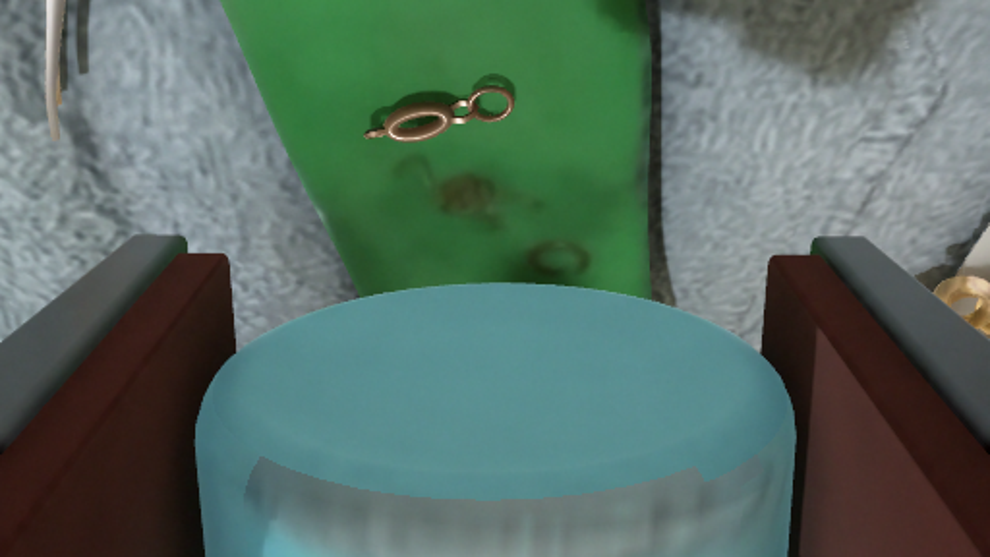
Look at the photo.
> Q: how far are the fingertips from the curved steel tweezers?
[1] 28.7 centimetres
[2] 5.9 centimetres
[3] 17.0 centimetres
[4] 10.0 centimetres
[2]
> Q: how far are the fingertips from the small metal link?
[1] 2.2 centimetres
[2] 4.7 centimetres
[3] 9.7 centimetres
[2]
